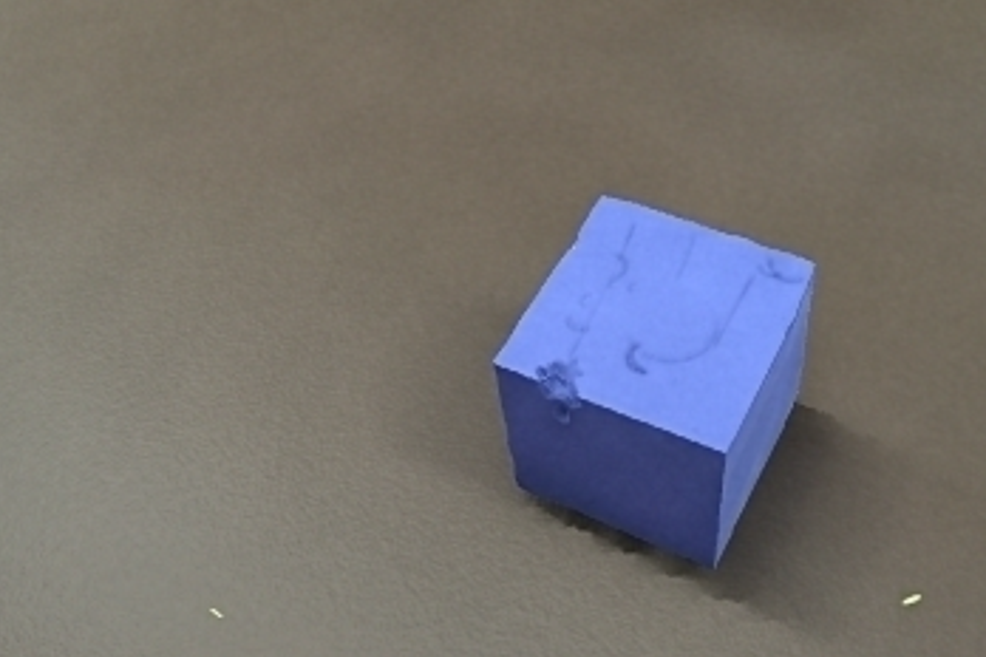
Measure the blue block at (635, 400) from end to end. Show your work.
Real span ≈ 8.0 cm
Edge pixels: (587, 515), (708, 229)
Span in the image = √((708 - 587)² + (515 - 229)²) = 311 px
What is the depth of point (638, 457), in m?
0.241
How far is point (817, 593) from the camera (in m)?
0.253
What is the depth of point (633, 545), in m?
0.273
